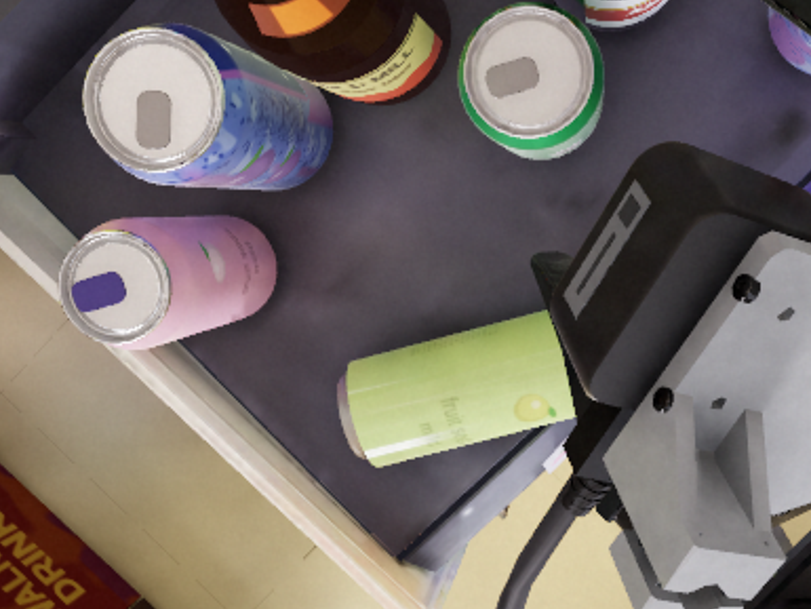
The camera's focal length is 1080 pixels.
Estimate depth: the pink can at (190, 291). Answer: Roughly 0.467 meters from the viewpoint.
How wide must the gripper open to fit around the pink can at (190, 291)? Answer: Probably around 0.058 meters.
